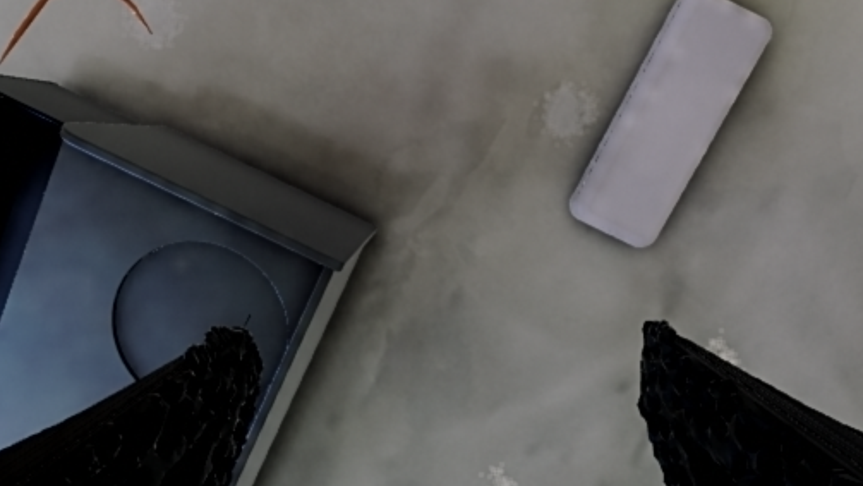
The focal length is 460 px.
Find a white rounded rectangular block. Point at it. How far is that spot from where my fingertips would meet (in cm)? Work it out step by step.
Where the fingertips would meet: pixel (443, 352), depth ≈ 9.6 cm
White rounded rectangular block: pixel (711, 38), depth ≈ 23.4 cm
Forward = object depth − fingertip depth = 23.4 − 9.6 = 13.8 cm
Right of the fingertips ≈ 14.0 cm
Down from the fingertips ≈ -11.4 cm
Straight-line distance = √(forward² + right² + down²) = √(13.8² + 14.0² + (-11.4)²) = 22.7 cm
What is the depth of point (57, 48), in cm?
26.9
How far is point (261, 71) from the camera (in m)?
0.265
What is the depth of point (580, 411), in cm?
28.3
